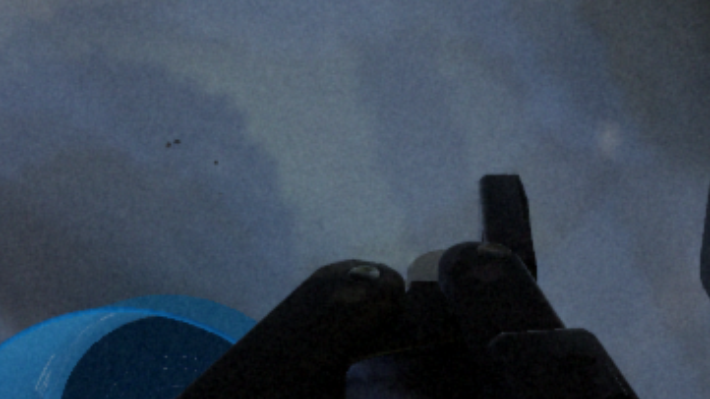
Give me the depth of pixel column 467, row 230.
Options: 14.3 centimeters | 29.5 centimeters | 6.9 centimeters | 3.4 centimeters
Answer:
29.5 centimeters
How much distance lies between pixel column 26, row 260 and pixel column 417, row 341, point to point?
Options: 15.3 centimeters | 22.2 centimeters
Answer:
22.2 centimeters
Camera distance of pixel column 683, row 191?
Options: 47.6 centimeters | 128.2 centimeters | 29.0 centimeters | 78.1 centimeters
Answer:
29.0 centimeters
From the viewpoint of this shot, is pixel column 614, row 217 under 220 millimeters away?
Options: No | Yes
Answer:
No
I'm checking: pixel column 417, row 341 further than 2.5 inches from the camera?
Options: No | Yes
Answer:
Yes
